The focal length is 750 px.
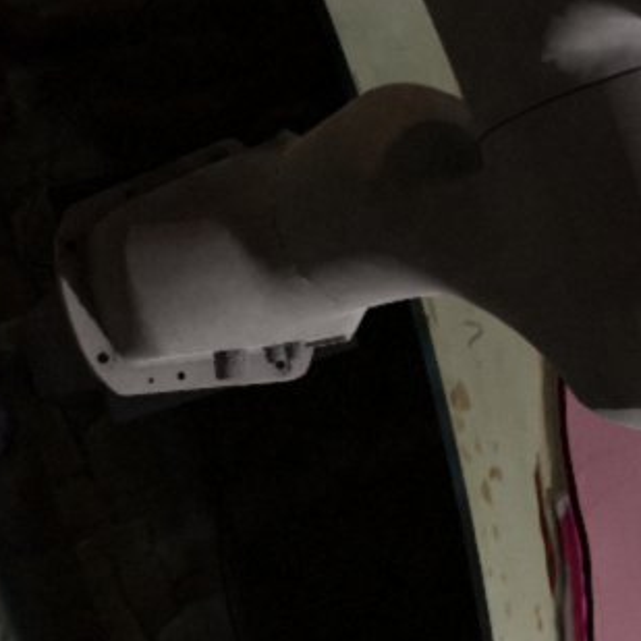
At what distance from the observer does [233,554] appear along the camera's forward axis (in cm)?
146.4

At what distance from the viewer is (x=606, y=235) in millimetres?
236

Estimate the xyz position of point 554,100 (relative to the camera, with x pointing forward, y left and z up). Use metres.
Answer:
(0.236, -0.080, 0.072)

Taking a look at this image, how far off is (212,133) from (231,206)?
1033mm

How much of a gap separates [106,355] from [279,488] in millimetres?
1086

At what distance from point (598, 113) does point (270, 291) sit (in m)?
0.249

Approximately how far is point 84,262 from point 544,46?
1.161 feet

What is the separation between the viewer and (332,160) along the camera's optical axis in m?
0.357

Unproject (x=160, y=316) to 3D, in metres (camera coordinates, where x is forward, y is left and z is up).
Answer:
(0.449, 0.097, 0.003)

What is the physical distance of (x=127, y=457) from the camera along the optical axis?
4.532 feet

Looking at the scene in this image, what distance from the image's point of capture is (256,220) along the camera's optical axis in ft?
1.409

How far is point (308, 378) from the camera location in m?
1.589

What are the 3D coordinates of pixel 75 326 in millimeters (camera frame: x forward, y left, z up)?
(482, 163, -4)

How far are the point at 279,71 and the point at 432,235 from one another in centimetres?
92.8

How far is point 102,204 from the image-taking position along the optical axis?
501 mm

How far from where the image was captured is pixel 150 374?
50.4 centimetres

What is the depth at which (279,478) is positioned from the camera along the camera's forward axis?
1.531m

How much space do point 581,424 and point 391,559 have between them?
1.029 meters
